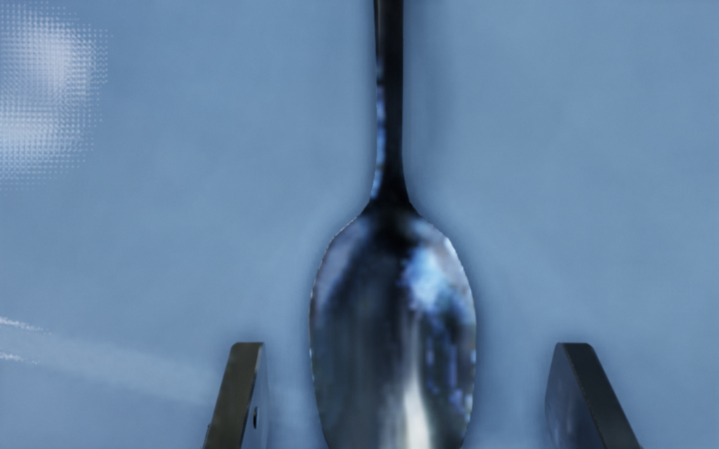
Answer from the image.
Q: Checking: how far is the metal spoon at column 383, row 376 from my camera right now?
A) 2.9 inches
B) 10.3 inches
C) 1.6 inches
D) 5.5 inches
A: D) 5.5 inches
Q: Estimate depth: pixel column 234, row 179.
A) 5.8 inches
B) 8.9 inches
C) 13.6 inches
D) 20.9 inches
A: A) 5.8 inches
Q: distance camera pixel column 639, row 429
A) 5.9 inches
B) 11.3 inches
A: A) 5.9 inches
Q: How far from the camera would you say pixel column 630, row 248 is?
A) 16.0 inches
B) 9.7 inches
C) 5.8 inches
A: C) 5.8 inches
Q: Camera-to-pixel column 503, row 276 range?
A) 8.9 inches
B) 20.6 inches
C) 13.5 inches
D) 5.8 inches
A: D) 5.8 inches
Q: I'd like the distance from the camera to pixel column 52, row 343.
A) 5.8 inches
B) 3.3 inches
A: A) 5.8 inches
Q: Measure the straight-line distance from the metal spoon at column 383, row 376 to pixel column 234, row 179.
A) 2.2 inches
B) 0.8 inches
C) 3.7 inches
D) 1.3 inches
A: A) 2.2 inches
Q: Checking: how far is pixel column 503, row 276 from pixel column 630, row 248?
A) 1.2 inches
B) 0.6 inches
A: A) 1.2 inches
